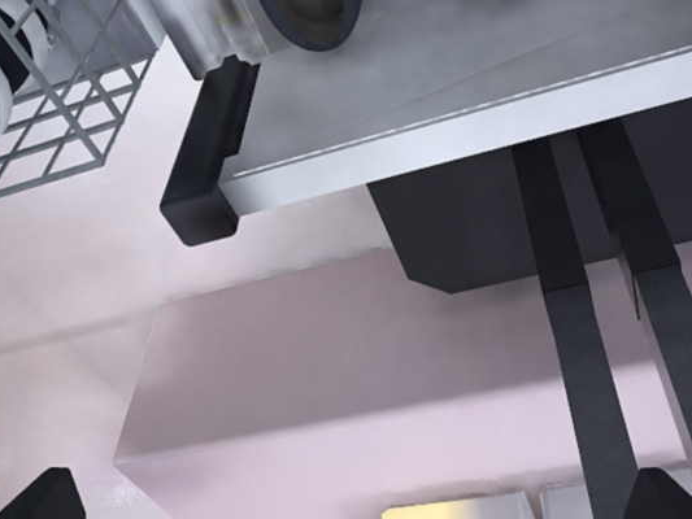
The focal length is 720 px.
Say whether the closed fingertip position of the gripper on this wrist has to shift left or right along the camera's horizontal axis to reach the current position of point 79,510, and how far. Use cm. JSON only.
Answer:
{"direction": "left", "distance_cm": 4.4}

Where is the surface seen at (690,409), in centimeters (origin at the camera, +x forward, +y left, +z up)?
(63.5, -30.5, -13.3)

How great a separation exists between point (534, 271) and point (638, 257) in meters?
0.48

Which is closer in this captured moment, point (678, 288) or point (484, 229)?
point (678, 288)

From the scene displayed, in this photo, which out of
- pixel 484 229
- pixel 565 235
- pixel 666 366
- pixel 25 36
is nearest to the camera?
pixel 25 36

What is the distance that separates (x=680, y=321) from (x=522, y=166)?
317 millimetres

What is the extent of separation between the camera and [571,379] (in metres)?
0.70

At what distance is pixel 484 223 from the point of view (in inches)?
46.49

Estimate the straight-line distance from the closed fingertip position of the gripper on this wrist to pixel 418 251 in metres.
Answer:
1.12

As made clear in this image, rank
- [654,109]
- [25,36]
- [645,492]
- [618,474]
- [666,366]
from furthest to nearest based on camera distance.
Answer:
[654,109] > [666,366] > [618,474] > [25,36] > [645,492]

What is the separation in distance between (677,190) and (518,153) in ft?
1.07

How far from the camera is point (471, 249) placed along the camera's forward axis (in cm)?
122.2

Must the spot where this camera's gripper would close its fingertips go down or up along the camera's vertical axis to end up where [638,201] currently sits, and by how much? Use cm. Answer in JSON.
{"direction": "up", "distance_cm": 10.4}

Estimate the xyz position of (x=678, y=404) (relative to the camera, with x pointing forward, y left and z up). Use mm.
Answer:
(647, -300, -130)

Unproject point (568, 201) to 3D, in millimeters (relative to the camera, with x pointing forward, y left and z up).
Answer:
(1142, -353, 92)

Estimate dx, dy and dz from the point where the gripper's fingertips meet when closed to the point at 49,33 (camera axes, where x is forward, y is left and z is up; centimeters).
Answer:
(36.1, 19.5, 18.5)

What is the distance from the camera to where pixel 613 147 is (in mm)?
905

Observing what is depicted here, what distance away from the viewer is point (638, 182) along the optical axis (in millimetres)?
848

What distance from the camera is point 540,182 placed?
0.91m

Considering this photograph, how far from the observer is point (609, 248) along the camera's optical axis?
3.962 ft

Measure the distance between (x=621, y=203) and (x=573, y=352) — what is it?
21.6cm

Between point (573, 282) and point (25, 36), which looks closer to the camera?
point (25, 36)

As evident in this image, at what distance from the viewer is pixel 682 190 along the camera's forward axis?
1.12m

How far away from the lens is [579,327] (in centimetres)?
73.8

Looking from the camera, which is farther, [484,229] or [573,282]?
[484,229]

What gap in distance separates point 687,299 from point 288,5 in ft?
1.62

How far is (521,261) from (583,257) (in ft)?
0.34
